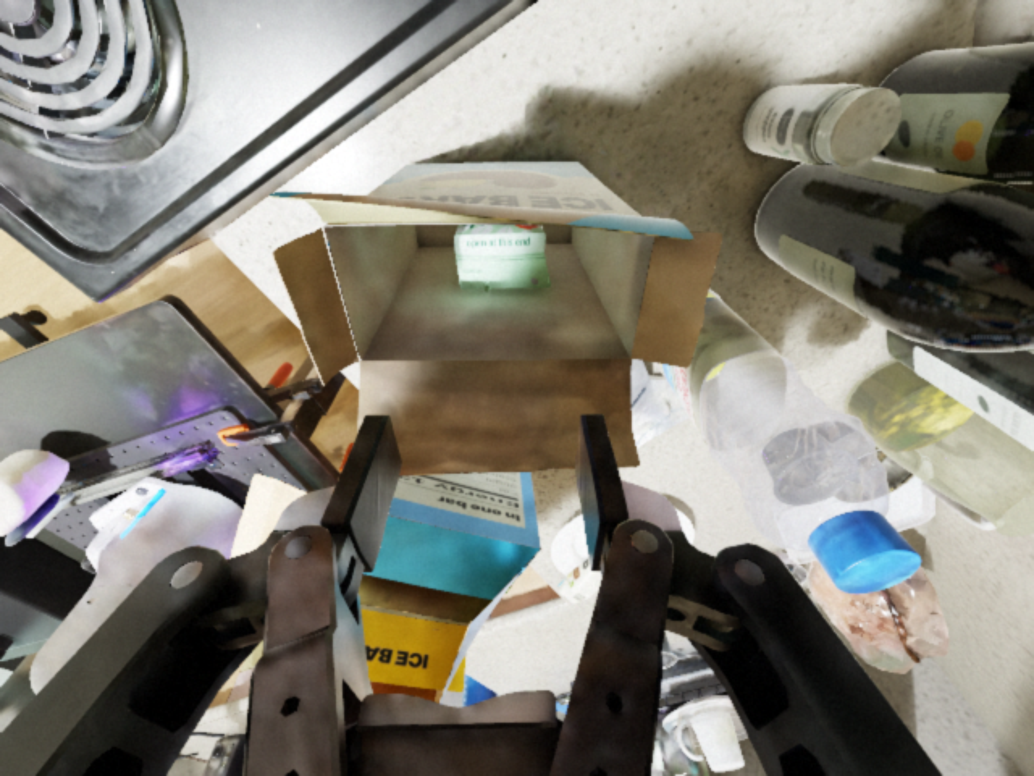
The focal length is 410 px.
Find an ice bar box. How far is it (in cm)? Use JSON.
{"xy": [506, 401], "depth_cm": 20.1}
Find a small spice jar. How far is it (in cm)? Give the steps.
Position in the image: (784, 115)
Edge pixels: (801, 86), (801, 163)
Size in the image = 163 − 86 = 77 px
Actual size ≈ 5.2 cm
Distance = focal length × actual size ÷ size in the image = 410 × 5.2 ÷ 77 = 27.7 cm
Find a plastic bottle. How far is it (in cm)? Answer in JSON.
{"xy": [768, 448], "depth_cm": 24.5}
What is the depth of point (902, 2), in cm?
29.1
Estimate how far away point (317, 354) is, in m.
0.176
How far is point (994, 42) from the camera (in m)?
0.294
